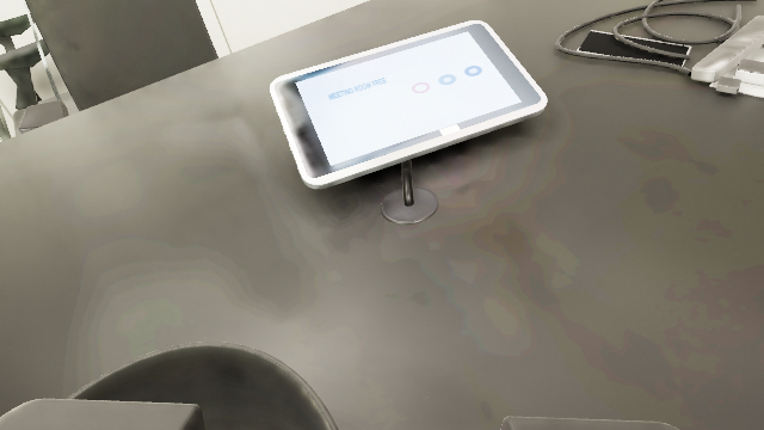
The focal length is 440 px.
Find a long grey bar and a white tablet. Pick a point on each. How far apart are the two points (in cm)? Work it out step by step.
Long grey bar: at (715, 60), depth ≈ 49.6 cm
White tablet: at (379, 85), depth ≈ 48.0 cm
Offset in the image plane ≈ 37.7 cm
Depth offset = 49.6 - 48.0 = 1.6 cm
Distance = √(offset in the image plane² + depth offset²) = √(37.7² + 1.6²) = 37.7 cm
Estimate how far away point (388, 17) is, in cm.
88.8
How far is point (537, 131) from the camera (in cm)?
47.8
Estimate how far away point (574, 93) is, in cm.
52.8
